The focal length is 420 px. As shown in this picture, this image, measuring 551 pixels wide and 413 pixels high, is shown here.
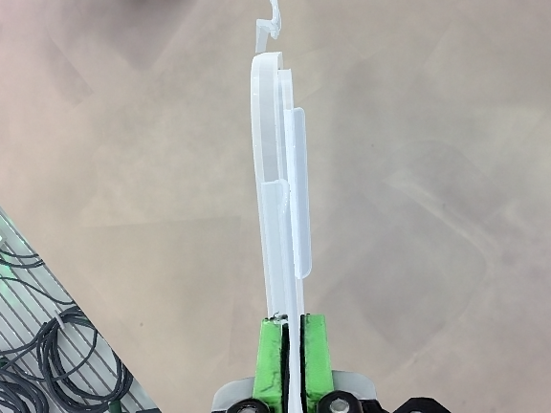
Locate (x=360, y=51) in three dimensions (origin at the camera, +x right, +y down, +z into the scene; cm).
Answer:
(8.2, -15.0, 40.1)

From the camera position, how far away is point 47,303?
0.720m

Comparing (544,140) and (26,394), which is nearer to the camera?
(544,140)

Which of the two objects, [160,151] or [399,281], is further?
[160,151]

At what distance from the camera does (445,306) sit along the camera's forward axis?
1.270 ft

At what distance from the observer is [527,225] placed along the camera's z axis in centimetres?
35.9

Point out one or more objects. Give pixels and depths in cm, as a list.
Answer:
- clear plastic lid (288, 175): 14.4 cm

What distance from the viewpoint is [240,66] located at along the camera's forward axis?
44.3 cm

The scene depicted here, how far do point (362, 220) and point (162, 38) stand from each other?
294mm

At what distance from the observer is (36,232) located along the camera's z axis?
546 millimetres

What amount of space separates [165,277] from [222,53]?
0.834ft

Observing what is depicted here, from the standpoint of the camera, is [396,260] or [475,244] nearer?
[475,244]

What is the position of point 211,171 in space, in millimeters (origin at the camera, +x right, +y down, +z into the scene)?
(-68, -38, 461)

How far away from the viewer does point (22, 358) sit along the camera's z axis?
74.8 cm

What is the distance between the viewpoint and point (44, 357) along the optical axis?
697 millimetres

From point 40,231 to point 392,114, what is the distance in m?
0.443

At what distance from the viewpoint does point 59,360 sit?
71.5 cm

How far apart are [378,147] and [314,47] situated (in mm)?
119
